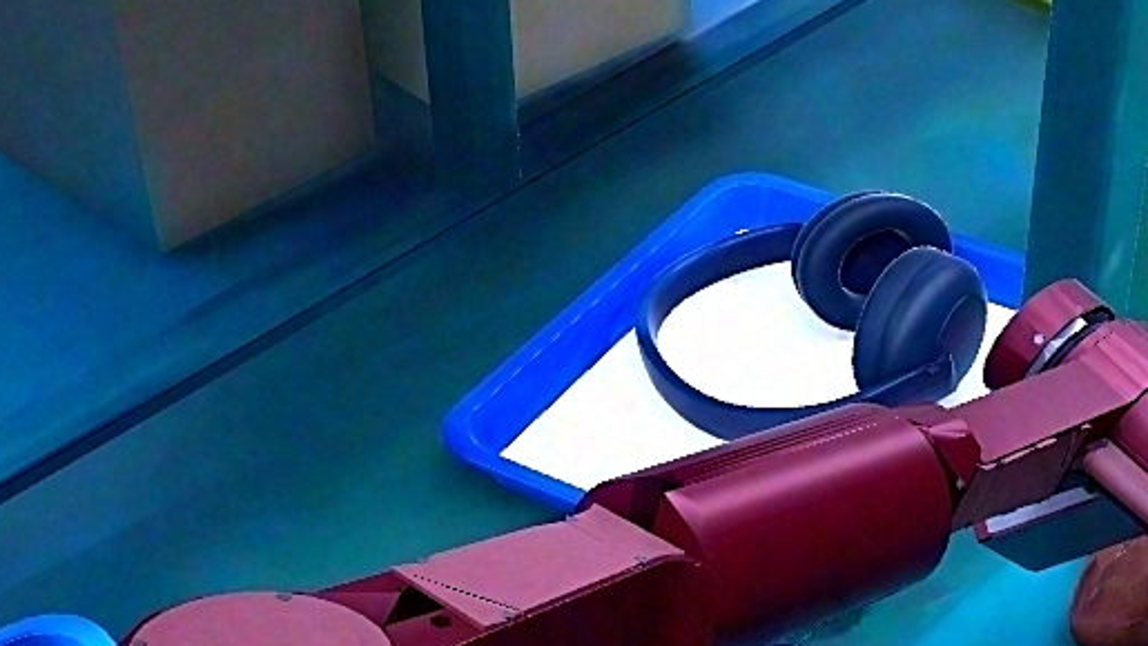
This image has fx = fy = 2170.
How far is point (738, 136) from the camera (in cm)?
147.3
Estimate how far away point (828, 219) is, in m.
1.253
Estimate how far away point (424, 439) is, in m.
1.212
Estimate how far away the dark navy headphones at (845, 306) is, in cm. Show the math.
True span ≈ 19.8 cm
Edge pixels: (637, 345), (982, 281)
Apparent span = √((982 - 637)² + (345 - 281)²) = 351 px
Depth = focal length × true span / apparent span = 2170 × 19.8 / 351 = 122.4 cm
